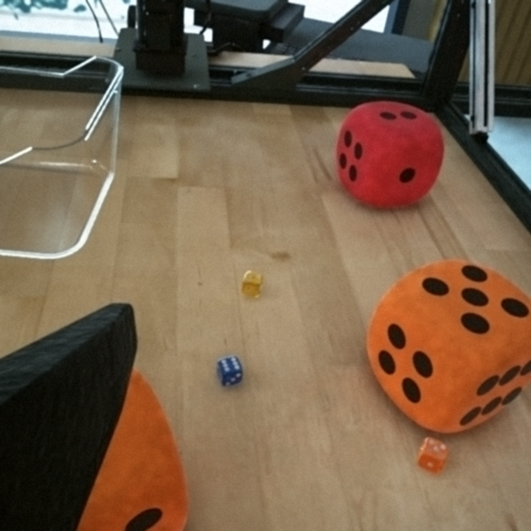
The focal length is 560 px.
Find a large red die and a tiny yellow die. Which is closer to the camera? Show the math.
Large red die: pixel (400, 137), depth ≈ 50.3 cm
Tiny yellow die: pixel (252, 284), depth ≈ 42.3 cm
Compare the depths: 42.3 < 50.3
Closer: tiny yellow die
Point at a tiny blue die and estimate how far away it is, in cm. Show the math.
Location: (229, 368)
Edges: (226, 357), (233, 384)
Apparent size = √((233 − 226)² + (384 − 357)²) = 28 px
Physical size ≈ 1.8 cm
Distance from the camera = focal length × physical size / apparent size = 560 × 1.8 / 28 = 36.0 cm
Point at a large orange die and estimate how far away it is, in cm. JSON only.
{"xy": [465, 323], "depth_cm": 31.4}
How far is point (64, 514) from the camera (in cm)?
8.4
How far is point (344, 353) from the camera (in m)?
0.397
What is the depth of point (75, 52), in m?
0.781
